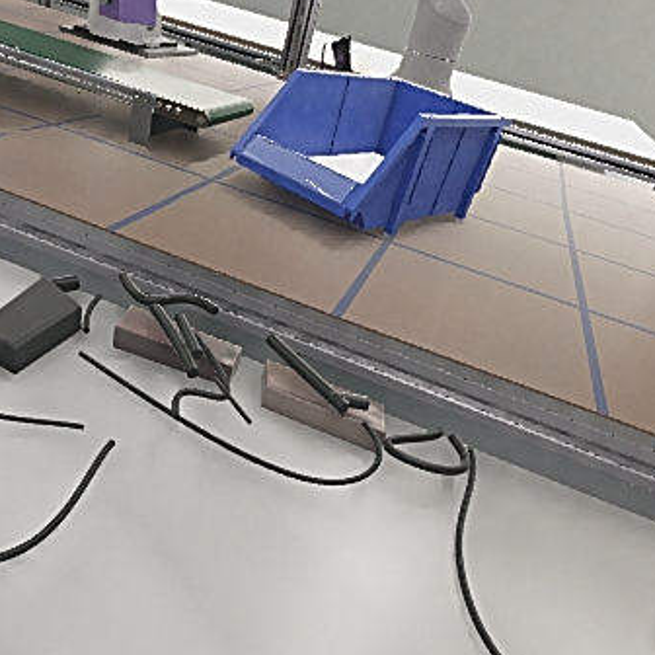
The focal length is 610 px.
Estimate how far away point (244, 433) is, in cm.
50.9
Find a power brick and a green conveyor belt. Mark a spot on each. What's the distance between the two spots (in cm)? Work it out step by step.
Power brick: at (8, 336), depth ≈ 49.7 cm
Green conveyor belt: at (20, 47), depth ≈ 85.0 cm
Gap in the image plane ≈ 45.3 cm
Depth gap = 85.0 − 49.7 = 35.3 cm
Total distance = √(gap in the image plane² + depth gap²) = √(45.3² + 35.3²) = 57.4 cm
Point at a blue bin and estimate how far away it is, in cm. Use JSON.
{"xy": [443, 178], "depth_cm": 81.3}
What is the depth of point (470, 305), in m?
0.641
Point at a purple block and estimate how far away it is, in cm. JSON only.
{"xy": [135, 0], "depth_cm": 82.8}
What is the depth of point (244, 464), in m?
0.478
